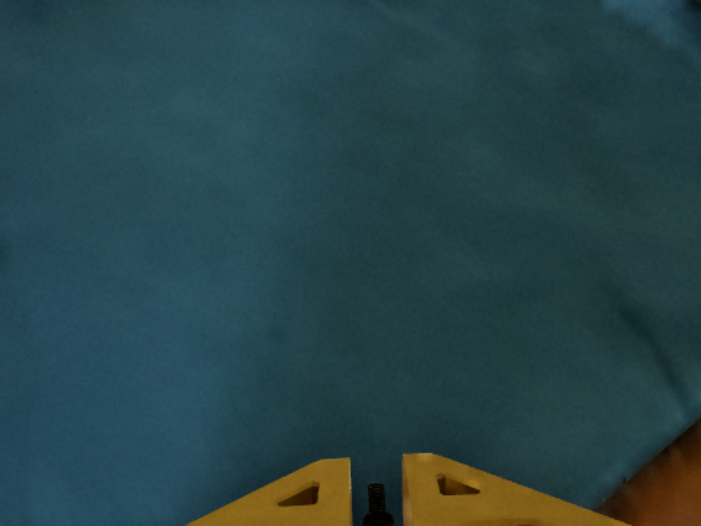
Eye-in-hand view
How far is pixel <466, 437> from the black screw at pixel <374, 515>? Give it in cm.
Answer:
2.8 cm
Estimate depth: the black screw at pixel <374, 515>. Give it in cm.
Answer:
9.2 cm
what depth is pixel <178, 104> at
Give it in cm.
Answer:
15.0 cm
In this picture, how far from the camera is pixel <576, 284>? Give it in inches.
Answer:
5.0 in
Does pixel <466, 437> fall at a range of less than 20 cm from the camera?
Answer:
yep
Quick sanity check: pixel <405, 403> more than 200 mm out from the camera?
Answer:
nope
